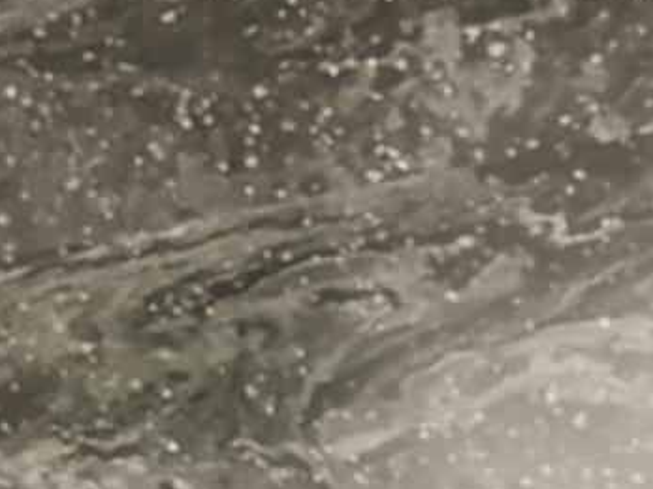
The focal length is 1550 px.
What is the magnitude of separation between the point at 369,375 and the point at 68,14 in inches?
2.99

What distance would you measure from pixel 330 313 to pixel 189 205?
0.095 ft

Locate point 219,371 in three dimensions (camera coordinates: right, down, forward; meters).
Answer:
(-0.018, 0.021, 0.254)

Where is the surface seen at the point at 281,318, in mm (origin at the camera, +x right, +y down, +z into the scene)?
(-7, 12, 253)

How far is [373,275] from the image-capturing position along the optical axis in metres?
0.253

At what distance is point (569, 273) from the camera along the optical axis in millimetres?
255

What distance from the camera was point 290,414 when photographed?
0.837ft

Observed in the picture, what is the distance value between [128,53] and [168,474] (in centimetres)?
6.9

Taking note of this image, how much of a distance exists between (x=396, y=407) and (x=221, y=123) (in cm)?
5.5

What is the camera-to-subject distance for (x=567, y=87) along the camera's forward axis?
0.823 ft

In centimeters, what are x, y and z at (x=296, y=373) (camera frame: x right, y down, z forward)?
(-0.5, 2.1, 25.4)

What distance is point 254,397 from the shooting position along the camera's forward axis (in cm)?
25.5

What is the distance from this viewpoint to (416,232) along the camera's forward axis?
0.253 meters

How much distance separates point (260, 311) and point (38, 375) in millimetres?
38

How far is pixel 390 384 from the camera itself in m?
0.255

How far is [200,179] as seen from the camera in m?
0.250

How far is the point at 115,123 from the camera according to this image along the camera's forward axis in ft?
0.814
